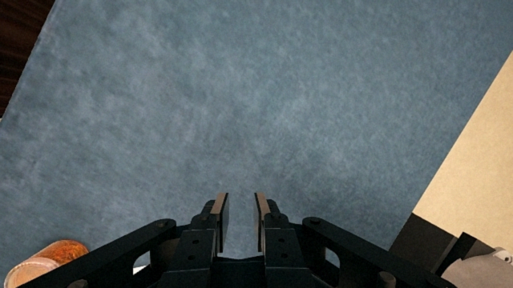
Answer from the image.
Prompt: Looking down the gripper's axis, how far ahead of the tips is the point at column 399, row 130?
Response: roughly 23.3 centimeters

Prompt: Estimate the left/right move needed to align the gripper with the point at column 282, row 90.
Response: 6.7 centimeters right

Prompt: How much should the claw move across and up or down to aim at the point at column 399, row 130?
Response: 27.6 centimeters right, 4.2 centimeters up

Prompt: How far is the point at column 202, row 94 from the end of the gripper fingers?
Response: roughly 26.4 centimeters

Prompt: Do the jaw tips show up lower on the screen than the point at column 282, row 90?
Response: yes

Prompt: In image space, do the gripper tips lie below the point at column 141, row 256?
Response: no

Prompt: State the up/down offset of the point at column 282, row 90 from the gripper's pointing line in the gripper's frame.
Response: 10.9 centimeters up

